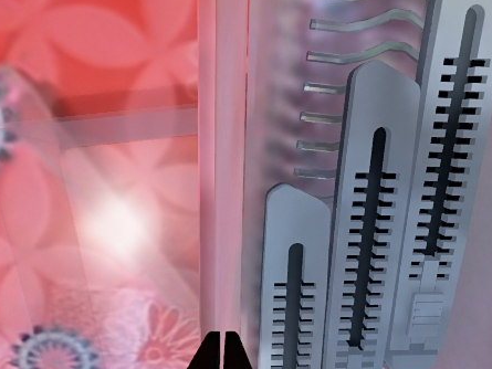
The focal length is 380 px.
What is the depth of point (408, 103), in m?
0.122
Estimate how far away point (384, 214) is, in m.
0.132
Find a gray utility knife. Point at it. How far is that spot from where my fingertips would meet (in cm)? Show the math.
Where the fingertips would meet: at (222, 347), depth ≈ 10.7 cm
Gray utility knife: at (301, 322), depth ≈ 14.3 cm
Ahead = object depth - fingertip depth = 14.3 - 10.7 = 3.6 cm
Right of the fingertips ≈ 2.8 cm
Down from the fingertips ≈ 0.3 cm
Distance = sqrt(ahead^2 + right^2 + down^2) = sqrt(3.6^2 + 2.8^2 + 0.3^2) = 4.6 cm
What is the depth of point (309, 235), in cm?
13.2
